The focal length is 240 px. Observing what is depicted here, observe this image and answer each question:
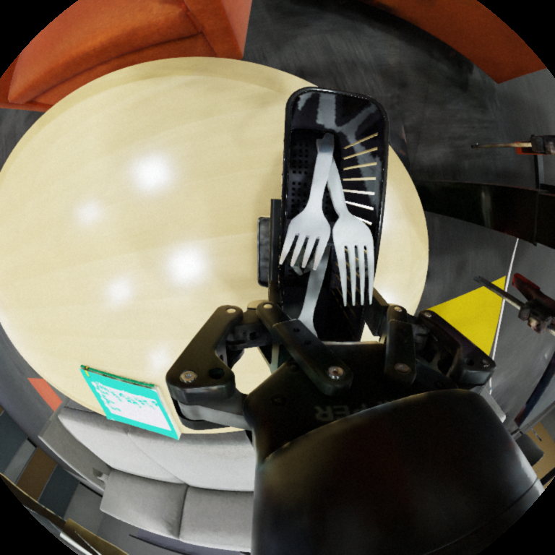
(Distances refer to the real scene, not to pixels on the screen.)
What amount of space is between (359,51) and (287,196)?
951 millimetres

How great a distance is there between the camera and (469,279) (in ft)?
2.88

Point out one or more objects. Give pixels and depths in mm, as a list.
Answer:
- white fork (305, 220): 146 mm
- green book (113, 394): 407 mm
- sofa (229, 508): 792 mm

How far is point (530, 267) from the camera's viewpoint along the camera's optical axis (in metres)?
0.84

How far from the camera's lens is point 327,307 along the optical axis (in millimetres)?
212

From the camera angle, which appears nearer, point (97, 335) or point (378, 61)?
point (97, 335)

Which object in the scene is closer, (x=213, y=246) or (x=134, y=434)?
(x=213, y=246)

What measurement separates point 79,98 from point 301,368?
465 millimetres

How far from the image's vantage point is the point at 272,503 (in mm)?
31

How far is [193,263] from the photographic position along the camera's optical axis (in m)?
0.30

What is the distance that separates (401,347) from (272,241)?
104 mm

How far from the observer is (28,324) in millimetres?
371

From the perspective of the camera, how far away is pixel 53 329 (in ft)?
1.20

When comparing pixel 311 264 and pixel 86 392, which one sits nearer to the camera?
pixel 311 264

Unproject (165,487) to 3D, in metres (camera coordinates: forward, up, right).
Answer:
(0.905, -1.274, -0.682)

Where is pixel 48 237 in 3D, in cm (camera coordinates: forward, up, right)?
(28.4, 7.4, -42.2)

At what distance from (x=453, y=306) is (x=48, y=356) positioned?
5.251ft

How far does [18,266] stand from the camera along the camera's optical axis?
0.31 metres
